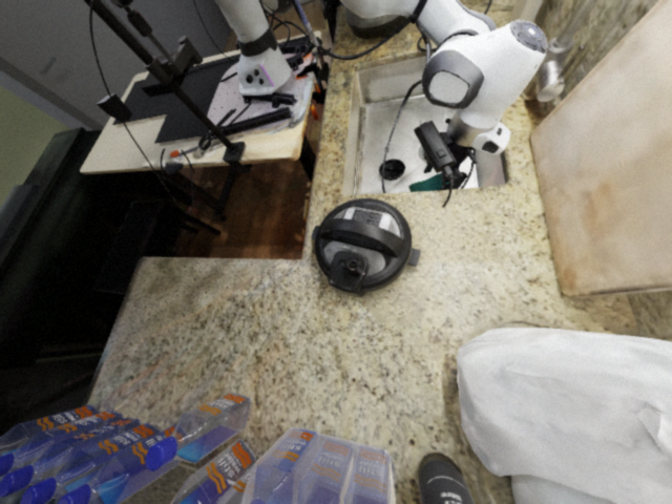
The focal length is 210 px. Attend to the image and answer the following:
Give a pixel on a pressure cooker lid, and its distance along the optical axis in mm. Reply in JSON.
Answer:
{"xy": [380, 224], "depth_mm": 459}

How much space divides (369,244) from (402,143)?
0.52 m

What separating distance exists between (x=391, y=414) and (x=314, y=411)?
151 millimetres

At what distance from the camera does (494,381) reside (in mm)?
253

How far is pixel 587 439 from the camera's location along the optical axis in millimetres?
190

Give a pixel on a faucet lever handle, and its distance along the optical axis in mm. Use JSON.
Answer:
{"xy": [546, 85], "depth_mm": 433}

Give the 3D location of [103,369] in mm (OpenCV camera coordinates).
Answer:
(-650, 327, 581)

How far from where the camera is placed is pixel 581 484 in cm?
20.9

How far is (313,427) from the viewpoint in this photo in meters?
0.41

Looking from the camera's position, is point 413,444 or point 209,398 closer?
point 413,444

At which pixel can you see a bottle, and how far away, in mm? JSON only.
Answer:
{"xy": [185, 439], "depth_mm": 320}

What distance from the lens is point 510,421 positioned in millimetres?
249

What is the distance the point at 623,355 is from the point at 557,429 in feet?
0.32

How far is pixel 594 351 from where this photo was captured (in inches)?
8.69

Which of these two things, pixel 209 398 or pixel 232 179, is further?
pixel 232 179

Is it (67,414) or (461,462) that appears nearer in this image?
(461,462)

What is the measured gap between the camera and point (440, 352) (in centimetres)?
39.8

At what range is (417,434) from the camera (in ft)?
1.21

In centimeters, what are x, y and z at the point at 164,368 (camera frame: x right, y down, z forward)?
(-44.2, 29.8, 53.4)

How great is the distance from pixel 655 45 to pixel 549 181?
7.61 inches
